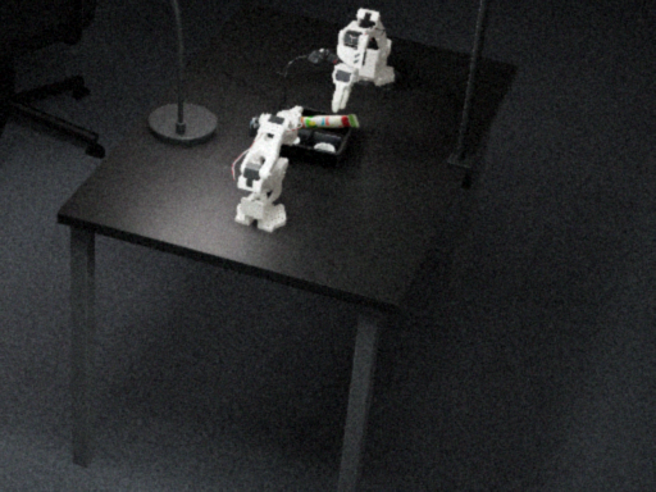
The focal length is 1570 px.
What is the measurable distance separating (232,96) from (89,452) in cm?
91.0

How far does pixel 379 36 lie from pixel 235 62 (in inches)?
15.60

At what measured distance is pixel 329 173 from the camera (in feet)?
11.50

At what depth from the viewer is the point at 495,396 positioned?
4058 mm

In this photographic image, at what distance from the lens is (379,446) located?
12.678 ft

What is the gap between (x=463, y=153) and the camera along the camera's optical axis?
3.56 meters

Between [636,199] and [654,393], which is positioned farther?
[636,199]

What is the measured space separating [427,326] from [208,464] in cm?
82.0

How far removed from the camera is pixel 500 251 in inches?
181.01

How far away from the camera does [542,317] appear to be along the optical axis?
4355 mm

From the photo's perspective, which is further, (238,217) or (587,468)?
(587,468)

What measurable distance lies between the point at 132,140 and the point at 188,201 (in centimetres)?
27.4

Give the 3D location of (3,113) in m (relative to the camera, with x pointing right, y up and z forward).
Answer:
(-0.993, 0.405, 4.790)

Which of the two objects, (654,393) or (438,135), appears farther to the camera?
(654,393)

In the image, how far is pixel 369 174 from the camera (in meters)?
3.52

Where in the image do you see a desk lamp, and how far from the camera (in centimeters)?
(178,124), 352.7 centimeters

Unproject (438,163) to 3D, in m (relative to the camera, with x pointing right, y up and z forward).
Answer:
(0.253, 0.189, 3.580)

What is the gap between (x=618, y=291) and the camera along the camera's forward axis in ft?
14.72
